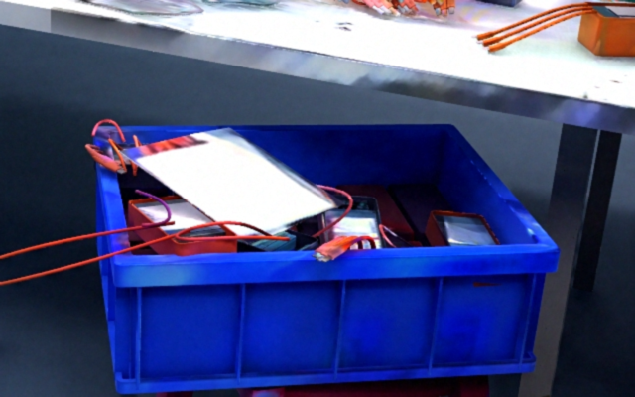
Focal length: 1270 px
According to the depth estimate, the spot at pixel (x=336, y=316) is 1.3 meters from the camera.
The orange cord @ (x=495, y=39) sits 1.5 meters from the camera.
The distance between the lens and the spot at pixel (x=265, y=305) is 1.3 meters.
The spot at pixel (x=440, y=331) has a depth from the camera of 1.4 meters.
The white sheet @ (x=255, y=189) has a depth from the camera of 1.4 meters.
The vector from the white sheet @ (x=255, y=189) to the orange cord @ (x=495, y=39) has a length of 0.3 meters.
